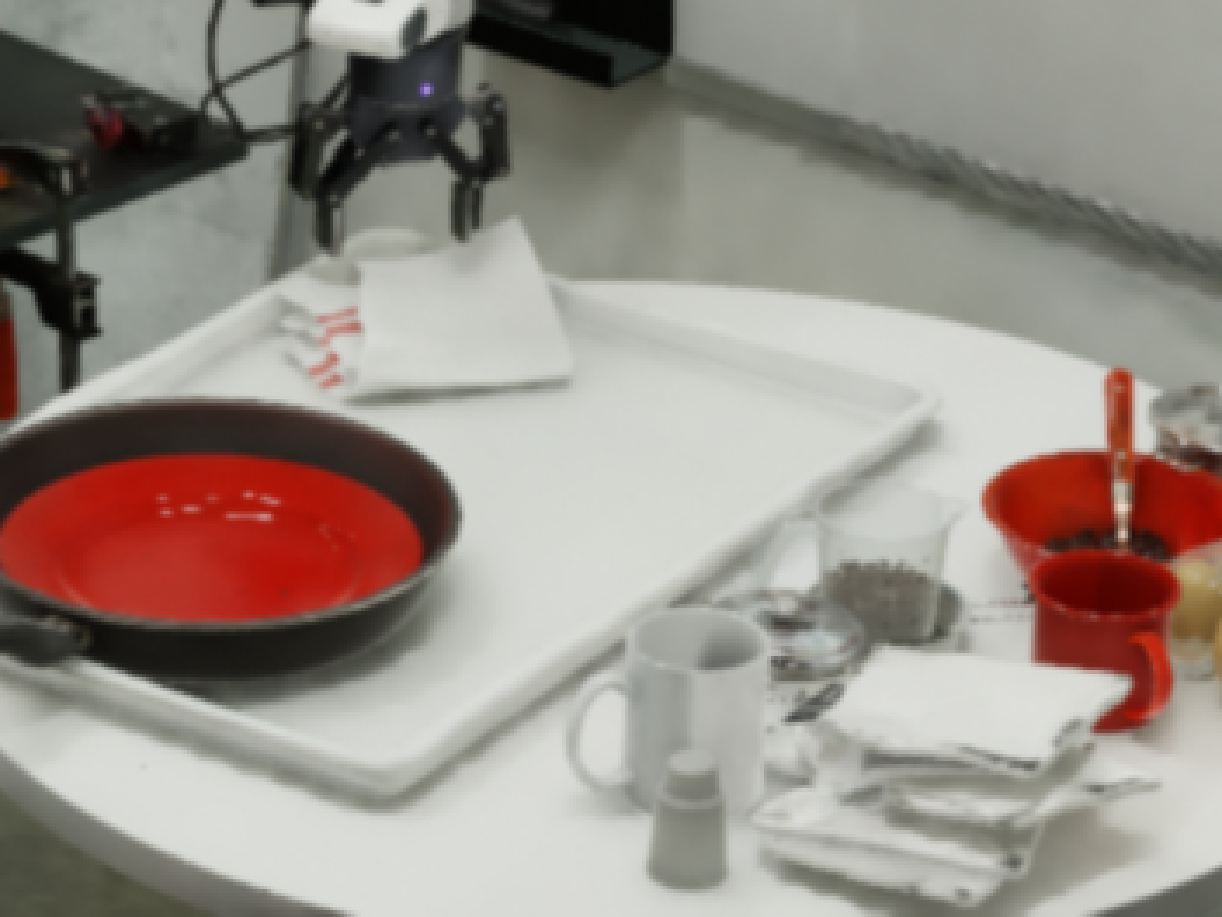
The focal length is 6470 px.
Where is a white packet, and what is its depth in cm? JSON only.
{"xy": [900, 720], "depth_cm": 364.4}
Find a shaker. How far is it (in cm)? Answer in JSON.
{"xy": [702, 863], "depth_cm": 361.1}
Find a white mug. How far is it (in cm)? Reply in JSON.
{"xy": [682, 651], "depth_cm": 372.9}
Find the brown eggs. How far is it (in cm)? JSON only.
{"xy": [1216, 571], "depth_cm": 385.1}
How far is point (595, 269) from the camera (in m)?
5.316
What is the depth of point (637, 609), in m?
3.873
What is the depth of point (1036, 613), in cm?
380.7
